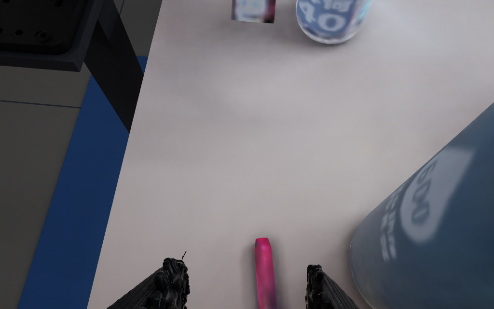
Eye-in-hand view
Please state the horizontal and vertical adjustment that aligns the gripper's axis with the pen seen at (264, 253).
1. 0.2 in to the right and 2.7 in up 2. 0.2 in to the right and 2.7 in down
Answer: 2. 0.2 in to the right and 2.7 in down
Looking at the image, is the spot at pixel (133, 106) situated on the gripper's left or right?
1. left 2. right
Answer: 1. left
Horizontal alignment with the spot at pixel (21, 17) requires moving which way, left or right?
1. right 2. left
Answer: 2. left
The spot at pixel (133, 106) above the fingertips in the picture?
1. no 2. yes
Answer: 2. yes
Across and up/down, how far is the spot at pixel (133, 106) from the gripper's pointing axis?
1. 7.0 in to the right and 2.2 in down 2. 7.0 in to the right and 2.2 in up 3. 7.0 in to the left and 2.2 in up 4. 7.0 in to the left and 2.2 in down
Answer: 4. 7.0 in to the left and 2.2 in down
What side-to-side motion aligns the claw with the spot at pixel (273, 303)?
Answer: 0.5 in to the right.
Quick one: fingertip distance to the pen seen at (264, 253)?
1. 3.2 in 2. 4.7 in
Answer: 2. 4.7 in
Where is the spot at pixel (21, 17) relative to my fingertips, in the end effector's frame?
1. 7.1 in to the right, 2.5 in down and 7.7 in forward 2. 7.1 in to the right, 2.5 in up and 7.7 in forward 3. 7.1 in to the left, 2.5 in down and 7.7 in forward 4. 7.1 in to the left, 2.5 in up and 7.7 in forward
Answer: 4. 7.1 in to the left, 2.5 in up and 7.7 in forward
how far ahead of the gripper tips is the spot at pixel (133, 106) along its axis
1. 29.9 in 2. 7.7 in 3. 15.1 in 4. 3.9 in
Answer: 3. 15.1 in
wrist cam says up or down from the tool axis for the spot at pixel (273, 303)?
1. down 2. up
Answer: 1. down
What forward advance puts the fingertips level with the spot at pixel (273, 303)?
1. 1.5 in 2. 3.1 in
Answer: 2. 3.1 in
